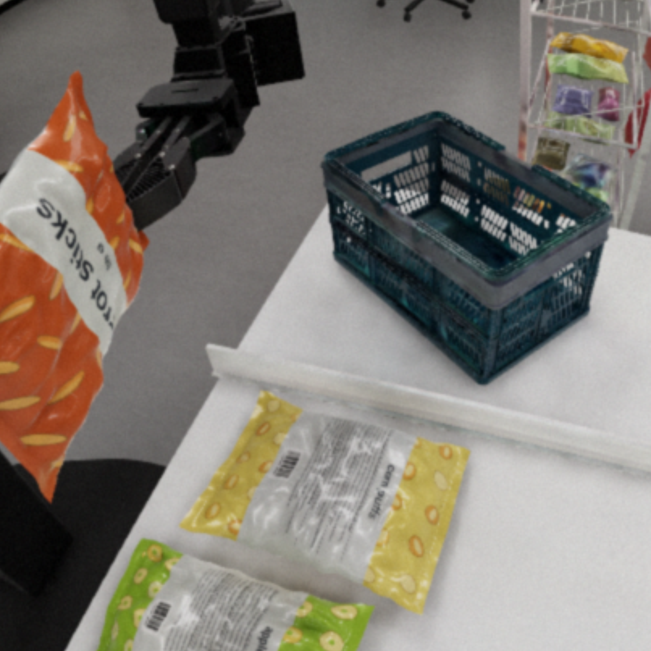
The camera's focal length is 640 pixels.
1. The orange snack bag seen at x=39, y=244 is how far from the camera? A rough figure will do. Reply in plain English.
The orange snack bag seen at x=39, y=244 sits 31 cm from the camera.
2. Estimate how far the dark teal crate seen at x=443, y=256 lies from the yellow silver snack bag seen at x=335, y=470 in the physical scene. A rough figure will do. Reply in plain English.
The estimated distance from the dark teal crate seen at x=443, y=256 to the yellow silver snack bag seen at x=335, y=470 is 25 cm.
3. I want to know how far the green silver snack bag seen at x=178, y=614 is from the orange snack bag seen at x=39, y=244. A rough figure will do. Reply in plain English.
The distance from the green silver snack bag seen at x=178, y=614 to the orange snack bag seen at x=39, y=244 is 34 cm.
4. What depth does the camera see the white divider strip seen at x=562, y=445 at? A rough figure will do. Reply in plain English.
Seen from the camera, the white divider strip seen at x=562, y=445 lies at a depth of 63 cm.
